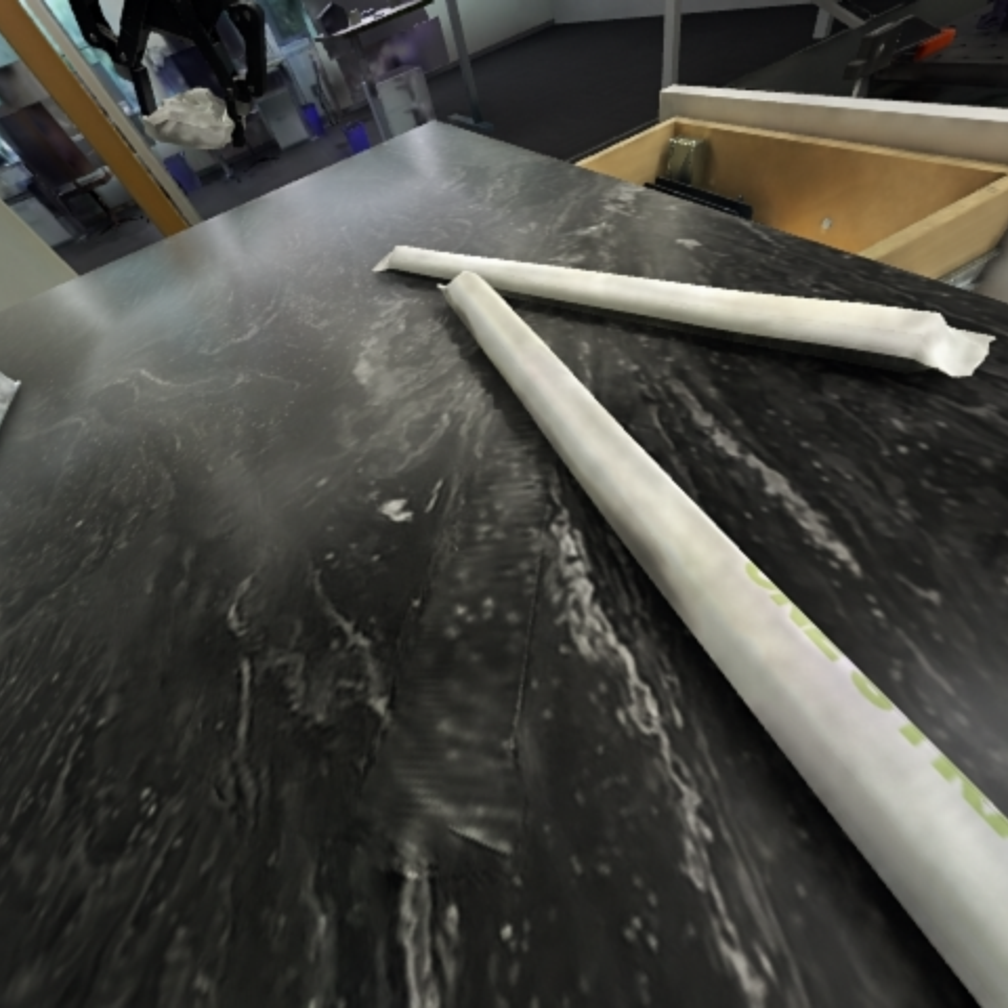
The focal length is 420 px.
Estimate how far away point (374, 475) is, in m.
0.138
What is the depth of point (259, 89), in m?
0.388
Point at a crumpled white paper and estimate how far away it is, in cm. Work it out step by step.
Position in the image: (202, 124)
Endpoints: (189, 90), (189, 146)
Size in the image = 146 - 90 = 56 px
Actual size ≈ 4.9 cm
Depth = focal length · actual size / size in the image = 420 · 4.9 / 56 = 36.8 cm
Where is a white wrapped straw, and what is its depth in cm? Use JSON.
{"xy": [786, 683], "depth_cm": 6.5}
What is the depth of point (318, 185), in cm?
38.5
